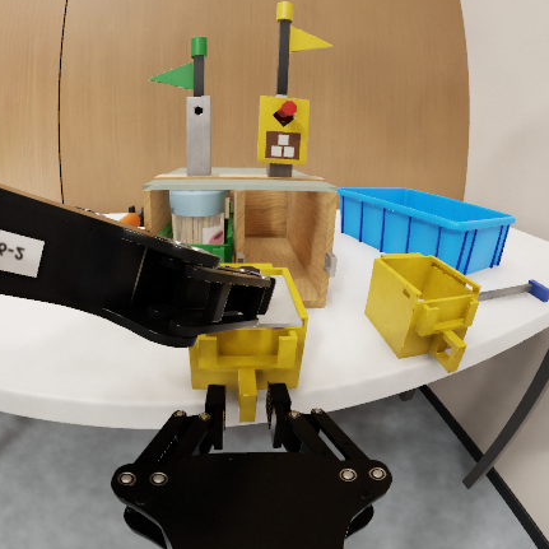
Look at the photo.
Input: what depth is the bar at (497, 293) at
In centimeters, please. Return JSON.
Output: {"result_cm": 27.1}
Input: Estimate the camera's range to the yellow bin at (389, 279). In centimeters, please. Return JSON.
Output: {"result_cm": 21.4}
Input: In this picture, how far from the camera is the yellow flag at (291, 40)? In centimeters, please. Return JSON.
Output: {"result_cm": 21.3}
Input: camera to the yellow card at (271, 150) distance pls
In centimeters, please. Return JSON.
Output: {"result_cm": 23.1}
